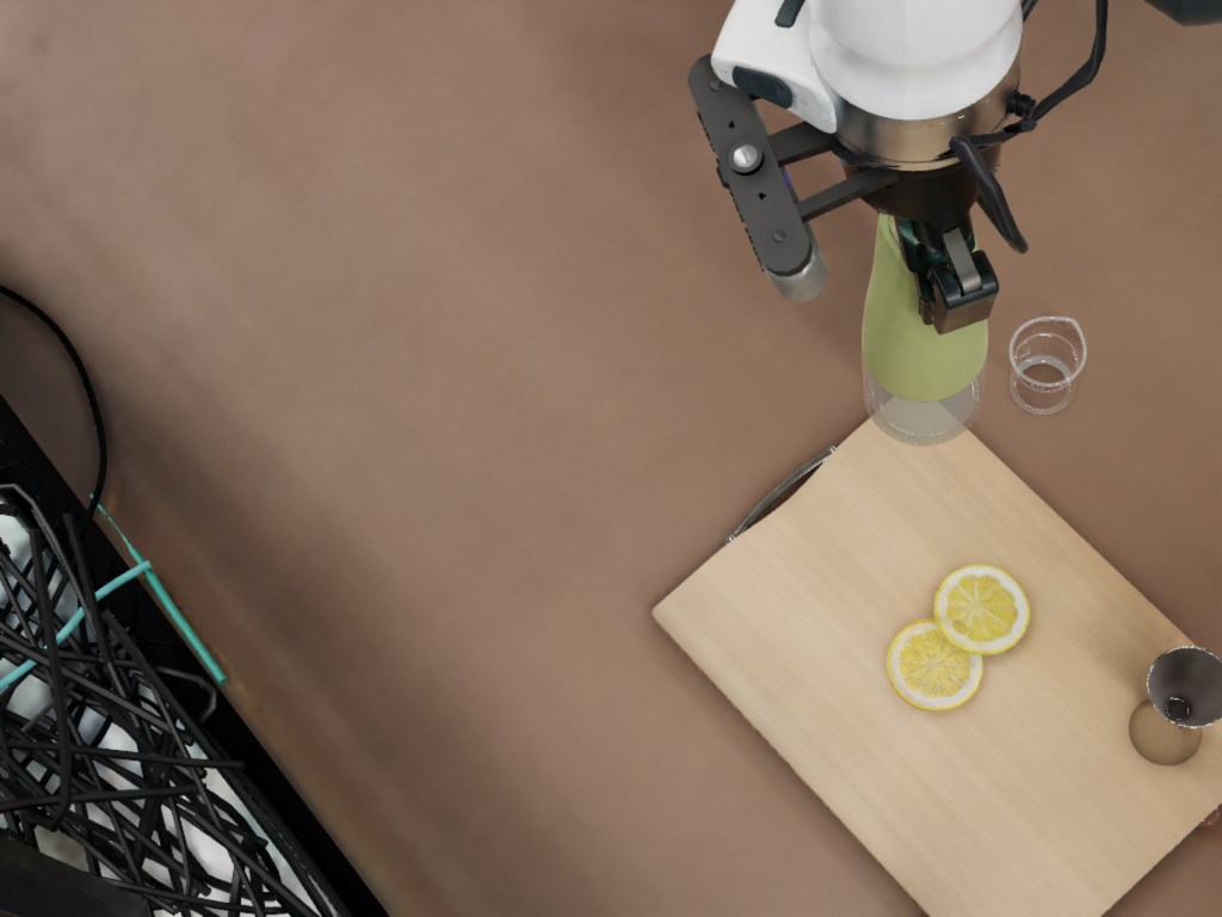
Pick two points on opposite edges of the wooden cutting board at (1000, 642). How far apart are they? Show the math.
Real span: about 24.0 cm
Opposite edges: (827, 807), (1097, 551)
Apparent span = sqrt((1097 - 827)^2 + (807 - 551)^2) = 372 px
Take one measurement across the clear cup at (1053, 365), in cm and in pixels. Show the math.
Real span: about 4.5 cm
Opposite edges: (1011, 365), (1083, 365)
Apparent span = 1083 - 1011 = 72 px
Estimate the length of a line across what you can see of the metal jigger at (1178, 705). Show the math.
Real span: about 3.9 cm
Opposite edges: (1148, 693), (1216, 721)
Apparent span = sqrt((1216 - 1148)^2 + (721 - 693)^2) = 74 px
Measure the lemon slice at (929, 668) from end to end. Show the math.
Real span: about 6.0 cm
Opposite edges: (893, 639), (968, 699)
Apparent span = sqrt((968 - 893)^2 + (699 - 639)^2) = 96 px
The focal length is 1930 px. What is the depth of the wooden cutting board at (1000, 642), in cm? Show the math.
Depth = focal length * real span / apparent span = 1930 * 24.0 / 372 = 124.5 cm
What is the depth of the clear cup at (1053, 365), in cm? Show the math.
Depth = focal length * real span / apparent span = 1930 * 4.5 / 72 = 120.6 cm
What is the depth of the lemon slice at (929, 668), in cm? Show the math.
Depth = focal length * real span / apparent span = 1930 * 6.0 / 96 = 120.6 cm
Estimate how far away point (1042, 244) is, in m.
1.338
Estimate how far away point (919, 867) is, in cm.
119.2
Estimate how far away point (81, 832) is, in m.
1.258
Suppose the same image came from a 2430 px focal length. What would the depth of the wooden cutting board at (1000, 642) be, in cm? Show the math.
Depth = focal length * real span / apparent span = 2430 * 24.0 / 372 = 156.8 cm
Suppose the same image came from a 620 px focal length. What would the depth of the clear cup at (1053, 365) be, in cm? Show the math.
Depth = focal length * real span / apparent span = 620 * 4.5 / 72 = 38.8 cm
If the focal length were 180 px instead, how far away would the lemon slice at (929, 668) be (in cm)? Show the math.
Depth = focal length * real span / apparent span = 180 * 6.0 / 96 = 11.2 cm
